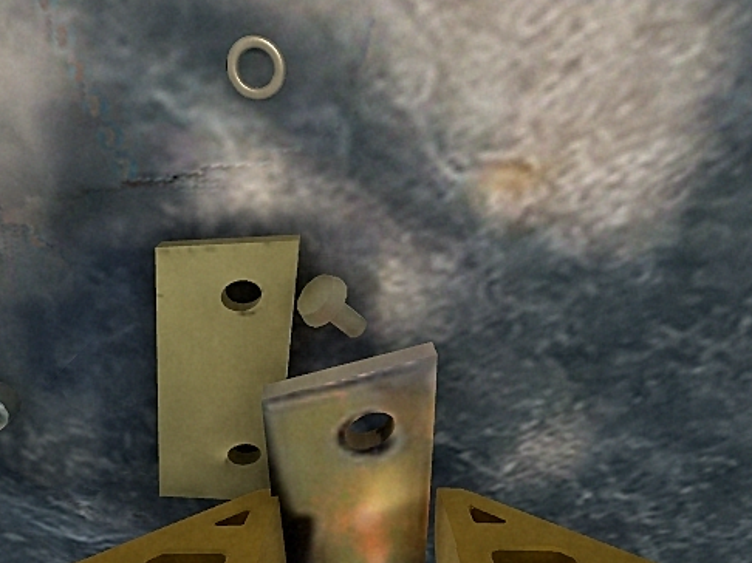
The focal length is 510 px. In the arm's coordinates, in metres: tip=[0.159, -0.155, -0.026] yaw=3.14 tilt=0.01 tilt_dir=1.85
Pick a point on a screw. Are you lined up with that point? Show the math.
Screw: pixel (328, 307)
Where the gripper would land: (359, 410)
Gap right in the picture ≈ -0.006 m
Gap up in the picture ≈ 0.032 m
Picture right, in the arm's axes = (cos(yaw), sin(yaw)) = (cos(3.14), sin(3.14)) = (-1.000, 0.002)
Picture up, in the arm's axes = (-sin(yaw), cos(yaw)) = (-0.002, -1.000)
Move = gap right × picture right + gap up × picture up = -0.006 × (-1.000, 0.002) + 0.032 × (-0.002, -1.000) = (0.006, -0.032) m
Goal = tip + move = (0.159, -0.155) + (0.006, -0.032) = (0.165, -0.187) m
Length of the move = √(0.006² + (-0.032)²) = 0.033 m
Lined up (within 0.02 m)? 0.033 ≥ 0.02, so no
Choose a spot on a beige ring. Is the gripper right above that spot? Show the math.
Beige ring: pixel (254, 95)
Where the gripper would land: (359, 410)
Gap right in the picture ≈ -0.017 m
Gap up in the picture ≈ 0.068 m
Picture right, in the arm's axes = (cos(yaw), sin(yaw)) = (cos(3.14), sin(3.14)) = (-1.000, 0.002)
Picture up, in the arm's axes = (-sin(yaw), cos(yaw)) = (-0.002, -1.000)
Move = gap right × picture right + gap up × picture up = -0.017 × (-1.000, 0.002) + 0.068 × (-0.002, -1.000) = (0.017, -0.068) m
Goal = tip + move = (0.159, -0.155) + (0.017, -0.068) = (0.176, -0.223) m
Length of the move = √(0.017² + (-0.068)²) = 0.070 m
Lined up (within 0.02 m)? 0.070 ≥ 0.02, so no
